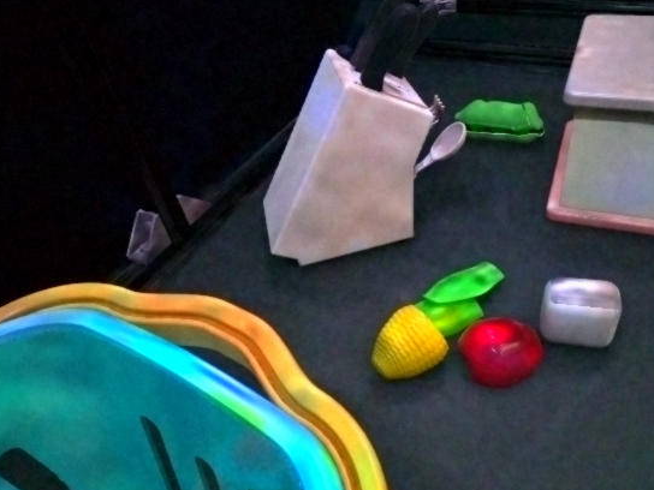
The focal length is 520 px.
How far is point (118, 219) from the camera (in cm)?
37.7
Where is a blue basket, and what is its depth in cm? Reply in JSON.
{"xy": [79, 364], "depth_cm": 20.8}
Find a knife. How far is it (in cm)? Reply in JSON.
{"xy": [408, 17], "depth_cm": 29.4}
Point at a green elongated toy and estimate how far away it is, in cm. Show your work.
Position in the image: (507, 112)
Edges: (456, 113), (539, 117)
Apparent span = √((539 - 456)² + (117 - 113)²) = 83 px
Physical span ≈ 7.8 cm
Depth = focal length · physical span / apparent span = 520 · 7.8 / 83 = 48.9 cm
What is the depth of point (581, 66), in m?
0.363
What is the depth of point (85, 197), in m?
0.350
